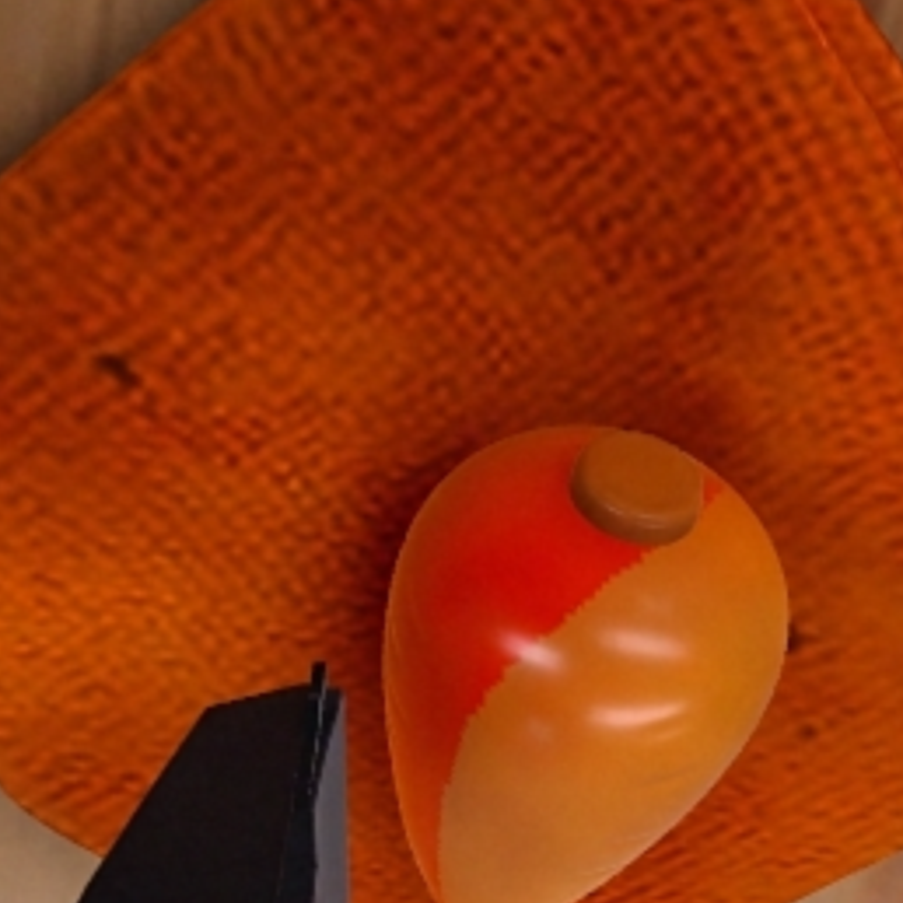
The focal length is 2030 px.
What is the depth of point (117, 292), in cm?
16.6
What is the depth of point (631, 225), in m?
0.16
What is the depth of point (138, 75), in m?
0.16
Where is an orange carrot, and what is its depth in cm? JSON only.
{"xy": [544, 656], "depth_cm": 15.2}
